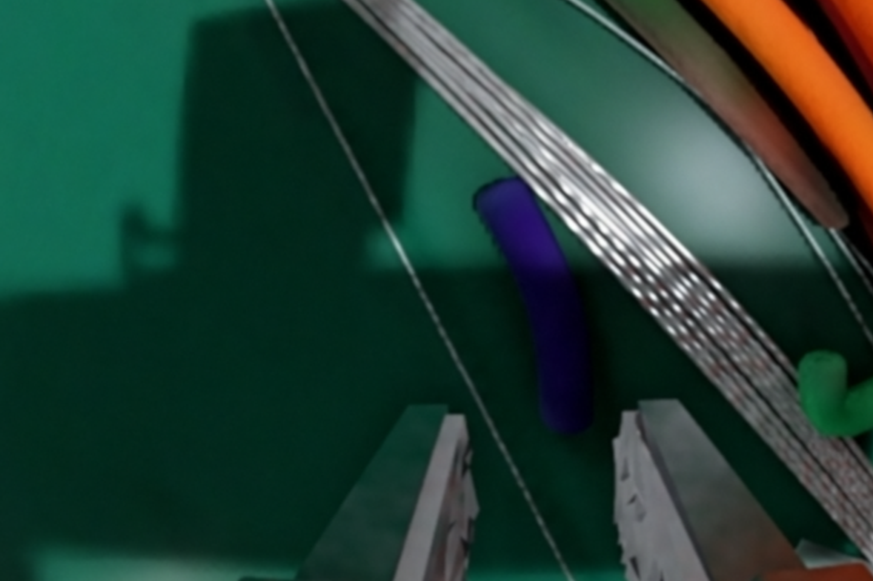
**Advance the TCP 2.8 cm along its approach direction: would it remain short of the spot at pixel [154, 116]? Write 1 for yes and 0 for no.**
0

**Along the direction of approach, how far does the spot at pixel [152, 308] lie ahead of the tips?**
Roughly 1.4 cm.

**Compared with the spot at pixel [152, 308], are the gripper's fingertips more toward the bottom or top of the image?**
The gripper's fingertips are closer to the bottom edge than the spot at pixel [152, 308].

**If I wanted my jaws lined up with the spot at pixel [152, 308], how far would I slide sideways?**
Looks like 5.5 cm to the left.

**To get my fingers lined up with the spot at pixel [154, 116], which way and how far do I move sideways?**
Roughly 5.2 cm to the left for the spot at pixel [154, 116].

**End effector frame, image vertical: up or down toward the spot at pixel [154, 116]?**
Needs to go up.

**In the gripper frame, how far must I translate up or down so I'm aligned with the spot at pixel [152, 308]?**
Roughly 1.7 cm up.

